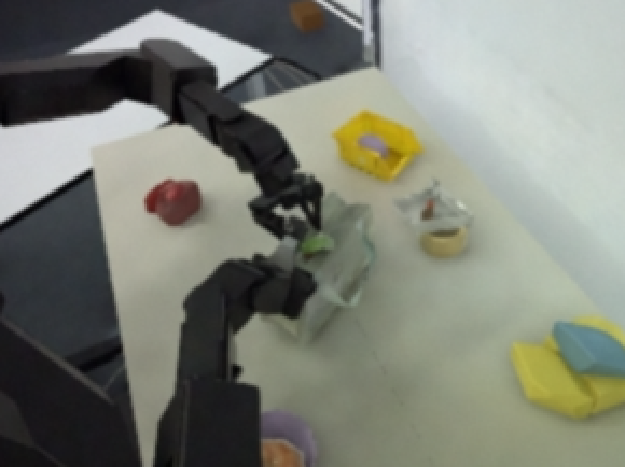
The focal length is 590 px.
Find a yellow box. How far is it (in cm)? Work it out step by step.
Pixel: (363, 123)
Edges: (353, 117), (400, 172)
Size in the image = √((400 - 353)² + (172 - 117)²) = 72 px
True size ≈ 17.7 cm
Depth = focal length · true size / size in the image = 590 · 17.7 / 72 = 145.0 cm
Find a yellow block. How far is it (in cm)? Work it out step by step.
Pixel: (559, 386)
Edges: (538, 404), (561, 357)
Size in the image = √((561 - 538)² + (404 - 357)²) = 52 px
True size ≈ 8.2 cm
Depth = focal length · true size / size in the image = 590 · 8.2 / 52 = 93.0 cm
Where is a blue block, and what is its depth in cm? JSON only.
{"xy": [576, 338], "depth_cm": 87.6}
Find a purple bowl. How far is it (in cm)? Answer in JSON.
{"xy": [283, 425], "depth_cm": 90.0}
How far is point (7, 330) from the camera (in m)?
0.567
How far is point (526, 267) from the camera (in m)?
1.135
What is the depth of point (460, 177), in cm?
133.4
